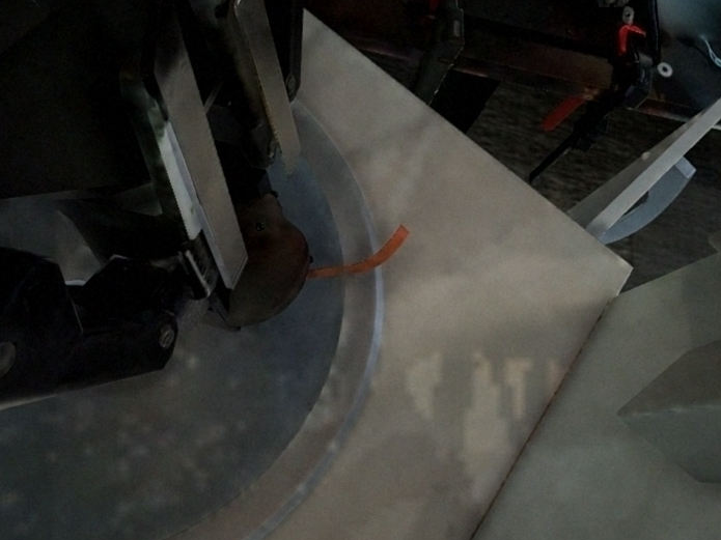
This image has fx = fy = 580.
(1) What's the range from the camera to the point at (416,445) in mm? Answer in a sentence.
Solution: The camera is 158 millimeters from the point at (416,445).
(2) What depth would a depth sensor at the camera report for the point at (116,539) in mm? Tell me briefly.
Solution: Around 149 millimeters.
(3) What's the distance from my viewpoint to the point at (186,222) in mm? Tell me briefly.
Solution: Around 113 millimeters.
